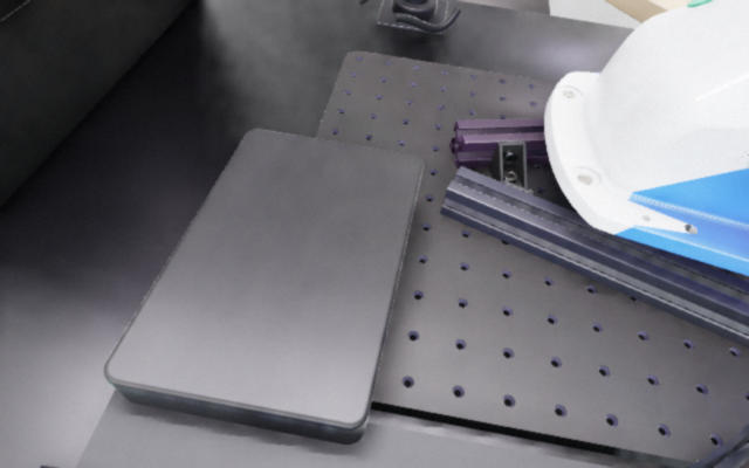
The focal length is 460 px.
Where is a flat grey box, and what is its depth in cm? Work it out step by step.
Pixel: (303, 273)
Edges: (169, 256), (393, 305)
Size in pixels = sqrt((393 - 169)^2 + (305 - 256)^2) = 229 px
Actual size ≈ 10.9 cm
Depth = focal length * actual size / size in pixels = 460 * 10.9 / 229 = 21.9 cm
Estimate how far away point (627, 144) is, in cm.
23.6
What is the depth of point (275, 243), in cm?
22.9
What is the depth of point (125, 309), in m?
0.254
